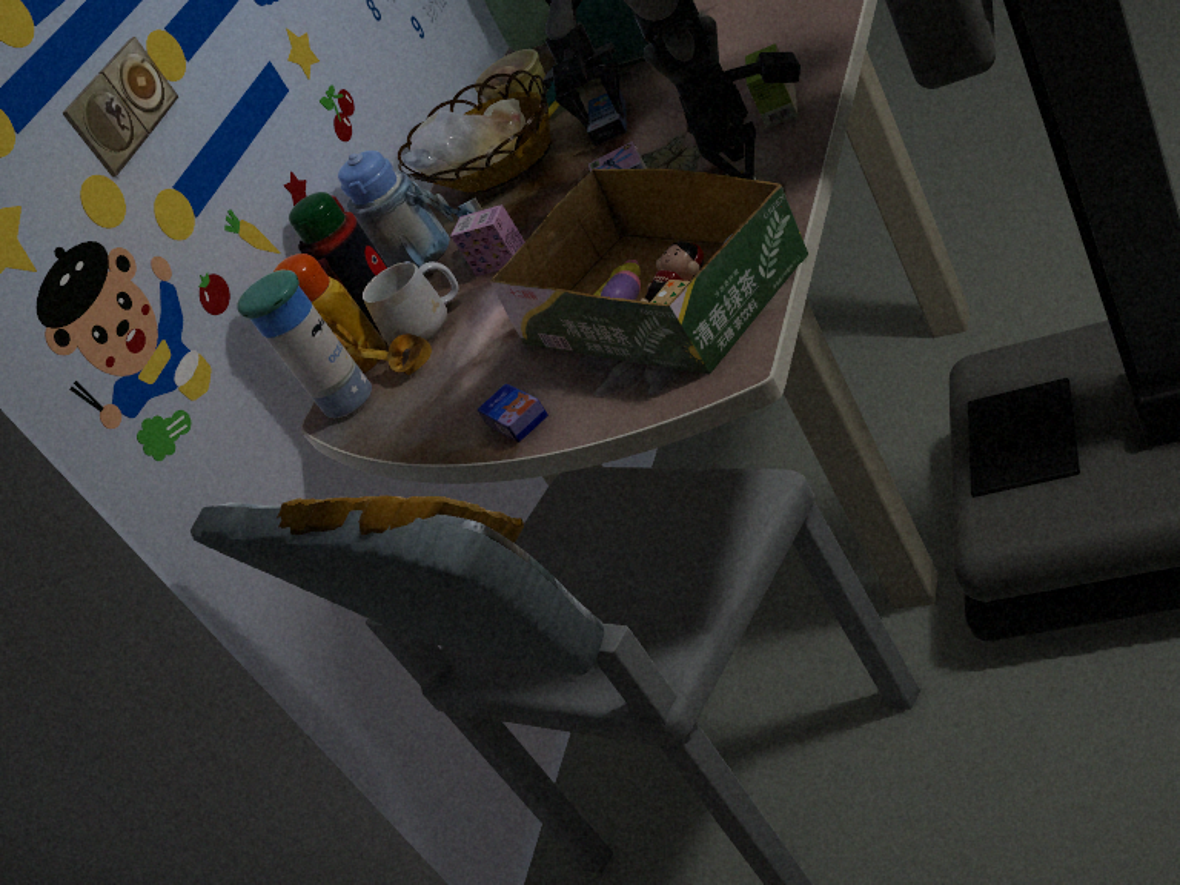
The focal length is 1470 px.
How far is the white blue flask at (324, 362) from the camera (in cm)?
181.1
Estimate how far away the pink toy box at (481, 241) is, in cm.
194.3
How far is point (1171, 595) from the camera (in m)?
1.929
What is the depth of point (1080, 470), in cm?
200.8
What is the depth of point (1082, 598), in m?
1.971
